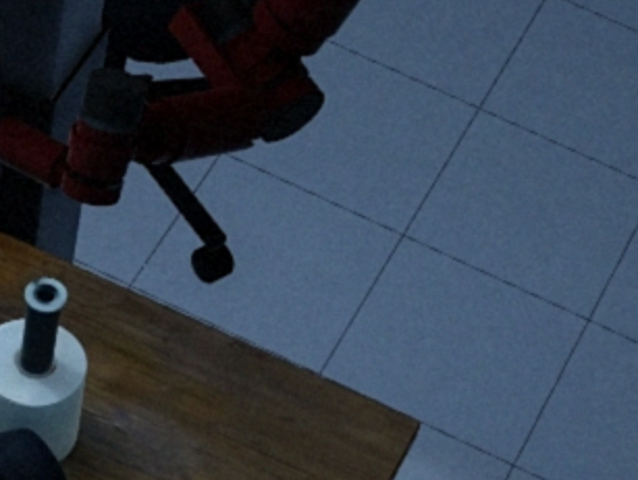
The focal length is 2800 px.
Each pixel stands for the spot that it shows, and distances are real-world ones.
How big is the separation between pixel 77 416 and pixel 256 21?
428mm

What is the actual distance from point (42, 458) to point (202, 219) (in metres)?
1.338

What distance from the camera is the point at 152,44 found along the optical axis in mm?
3582

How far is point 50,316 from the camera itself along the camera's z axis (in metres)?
2.623

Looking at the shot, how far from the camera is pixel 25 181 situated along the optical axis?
3208 millimetres

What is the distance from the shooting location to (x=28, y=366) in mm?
2683

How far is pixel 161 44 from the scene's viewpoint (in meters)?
3.583

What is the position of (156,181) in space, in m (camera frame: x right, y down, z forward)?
(-0.231, -0.083, 3.991)

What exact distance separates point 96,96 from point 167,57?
3.371 ft

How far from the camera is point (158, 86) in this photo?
160.29 inches

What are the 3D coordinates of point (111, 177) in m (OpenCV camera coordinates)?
(-0.194, -0.058, 2.613)

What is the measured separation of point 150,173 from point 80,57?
0.836 m

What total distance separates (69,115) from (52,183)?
1.811ft

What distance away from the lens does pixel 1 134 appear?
104.83 inches

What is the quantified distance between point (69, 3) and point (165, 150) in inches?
17.01

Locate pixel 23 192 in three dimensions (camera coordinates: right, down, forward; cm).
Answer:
(-33.9, -5.5, 322.3)

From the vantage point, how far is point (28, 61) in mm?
3077

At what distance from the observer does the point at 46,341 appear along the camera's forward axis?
8.701 ft
